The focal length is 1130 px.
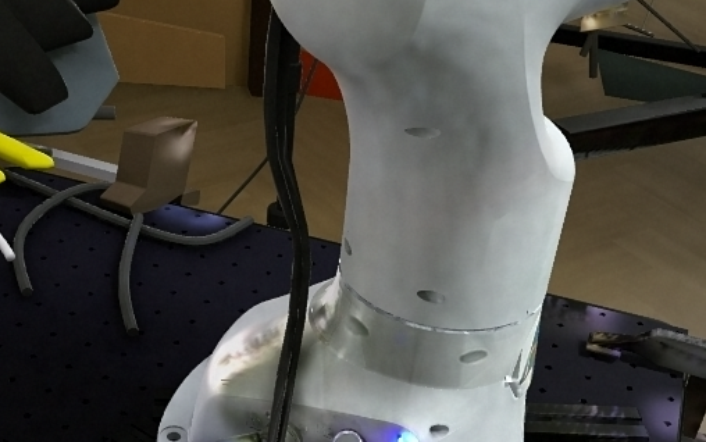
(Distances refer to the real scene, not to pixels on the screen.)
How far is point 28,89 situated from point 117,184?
0.790 m

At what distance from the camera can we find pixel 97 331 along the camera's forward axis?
0.852 metres

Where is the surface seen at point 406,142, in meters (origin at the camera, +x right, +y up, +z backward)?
(0.024, 0.035, -0.515)

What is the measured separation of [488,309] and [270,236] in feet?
1.470

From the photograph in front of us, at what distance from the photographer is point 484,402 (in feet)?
1.973

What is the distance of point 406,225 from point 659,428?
36.5 cm

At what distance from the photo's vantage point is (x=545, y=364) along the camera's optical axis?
0.874 meters

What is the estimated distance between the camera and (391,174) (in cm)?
53.7

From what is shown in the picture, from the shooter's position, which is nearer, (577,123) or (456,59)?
(456,59)

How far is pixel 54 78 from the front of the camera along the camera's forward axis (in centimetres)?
177.1

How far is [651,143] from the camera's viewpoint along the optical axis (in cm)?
103.9

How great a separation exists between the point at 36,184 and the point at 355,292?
1.688 ft

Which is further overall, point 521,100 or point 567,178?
point 567,178

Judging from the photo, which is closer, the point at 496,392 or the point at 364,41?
the point at 364,41

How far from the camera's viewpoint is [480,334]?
57.6 cm

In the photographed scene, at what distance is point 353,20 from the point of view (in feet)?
1.438

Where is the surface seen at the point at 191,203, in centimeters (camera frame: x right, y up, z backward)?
(-15.2, 1.6, -105.6)
